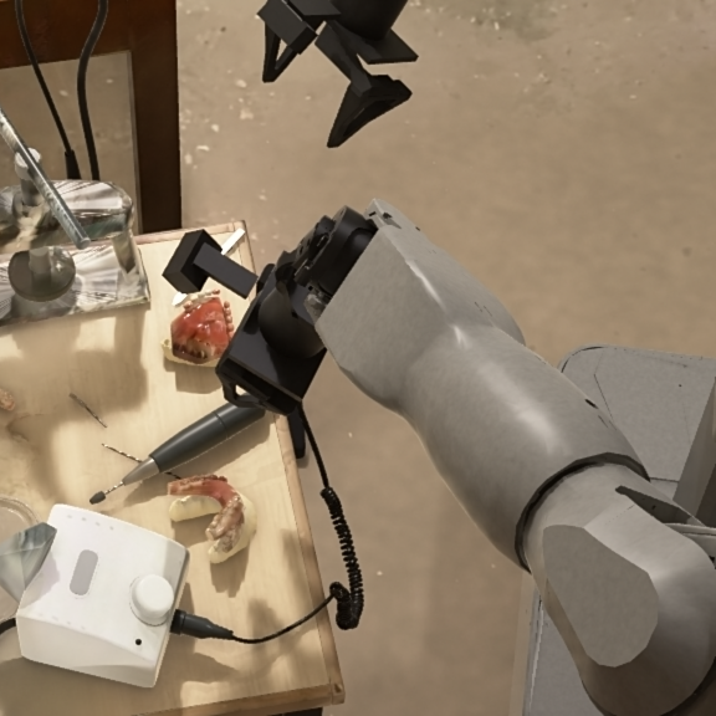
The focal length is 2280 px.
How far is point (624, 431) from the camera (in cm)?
235.6
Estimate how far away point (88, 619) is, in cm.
173.5
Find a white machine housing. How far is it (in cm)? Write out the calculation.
Location: (86, 620)
Edges: (50, 512), (155, 684)
Apparent span = √((155 − 50)² + (684 − 512)²) = 202 px
True span ≈ 15.6 cm
Depth = focal length × true span ÷ apparent span = 2280 × 15.6 ÷ 202 = 176.1 cm
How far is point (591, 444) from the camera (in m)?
1.35
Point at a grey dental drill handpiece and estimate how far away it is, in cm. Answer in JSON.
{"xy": [197, 436], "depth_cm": 188.0}
